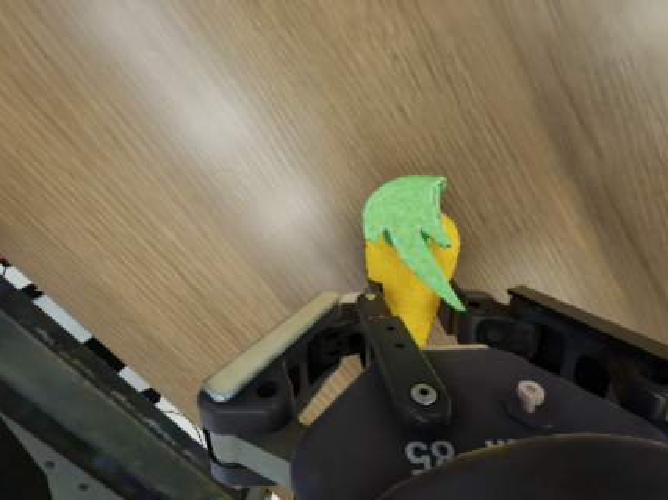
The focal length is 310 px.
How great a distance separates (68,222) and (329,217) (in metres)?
0.140

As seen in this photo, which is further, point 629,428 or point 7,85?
point 7,85

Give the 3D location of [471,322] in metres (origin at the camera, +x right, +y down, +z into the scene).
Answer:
(0.056, 0.029, 0.118)

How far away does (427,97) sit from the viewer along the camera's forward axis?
0.146 meters

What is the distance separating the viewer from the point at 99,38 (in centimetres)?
14.9

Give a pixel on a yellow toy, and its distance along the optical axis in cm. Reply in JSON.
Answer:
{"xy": [416, 263], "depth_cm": 9.8}

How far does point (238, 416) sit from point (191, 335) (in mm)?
137

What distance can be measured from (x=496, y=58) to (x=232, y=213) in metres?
0.153

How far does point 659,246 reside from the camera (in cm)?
16.1

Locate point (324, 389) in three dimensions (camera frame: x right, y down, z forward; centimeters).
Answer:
(-0.5, 9.3, 20.4)

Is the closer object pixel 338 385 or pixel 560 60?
pixel 560 60

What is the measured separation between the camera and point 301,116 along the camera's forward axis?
153 millimetres

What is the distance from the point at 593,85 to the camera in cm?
14.0

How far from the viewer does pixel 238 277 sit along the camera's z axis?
0.596 feet

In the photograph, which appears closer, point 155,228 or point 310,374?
point 310,374

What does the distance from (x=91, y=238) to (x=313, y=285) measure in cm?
12.3

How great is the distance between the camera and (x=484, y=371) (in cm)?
8.2

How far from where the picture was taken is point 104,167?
0.167m
